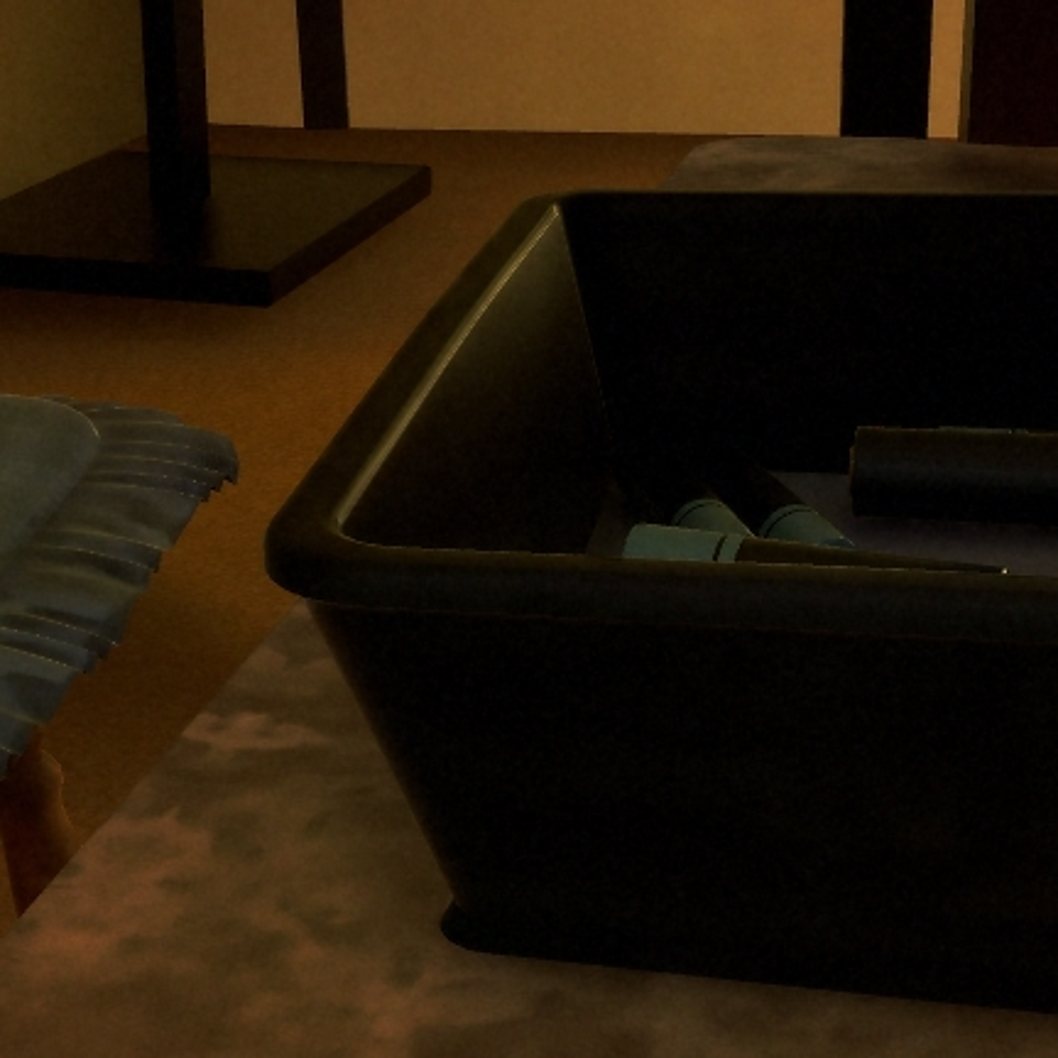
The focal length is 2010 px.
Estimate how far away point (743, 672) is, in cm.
18.5
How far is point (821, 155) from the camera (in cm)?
60.2
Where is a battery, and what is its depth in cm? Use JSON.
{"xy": [919, 459], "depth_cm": 30.2}
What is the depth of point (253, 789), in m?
0.255
